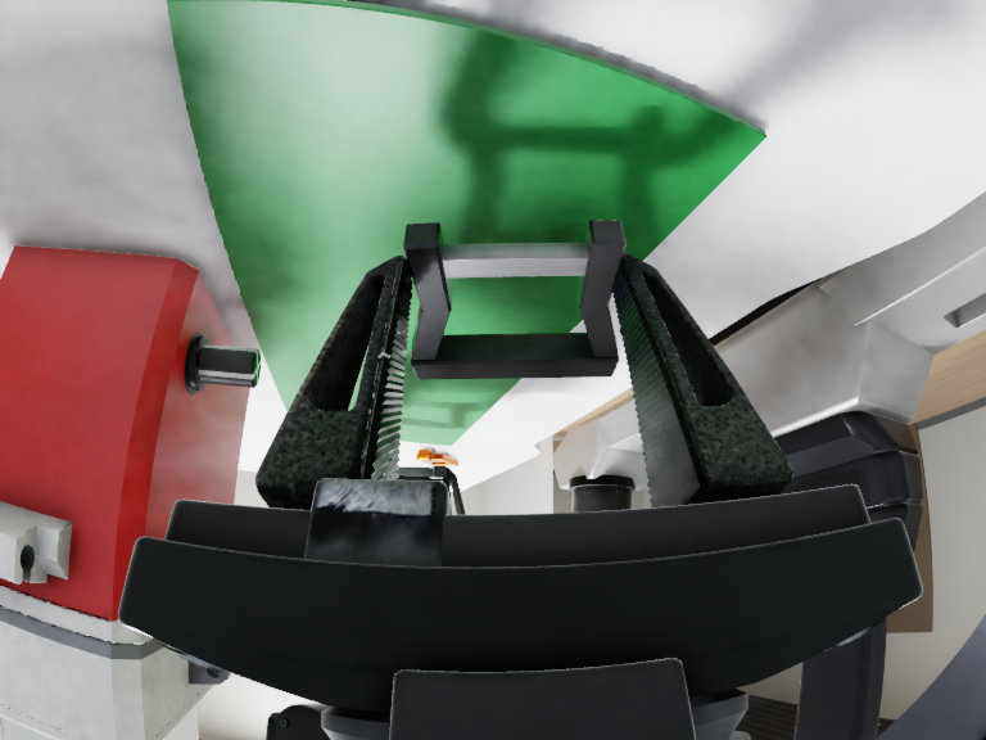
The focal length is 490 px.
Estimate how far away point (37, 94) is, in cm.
8.2
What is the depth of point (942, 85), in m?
0.076
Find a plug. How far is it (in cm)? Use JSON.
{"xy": [231, 361], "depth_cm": 18.5}
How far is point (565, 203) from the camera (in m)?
0.140
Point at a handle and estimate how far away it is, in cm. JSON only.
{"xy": [596, 292], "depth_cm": 12.3}
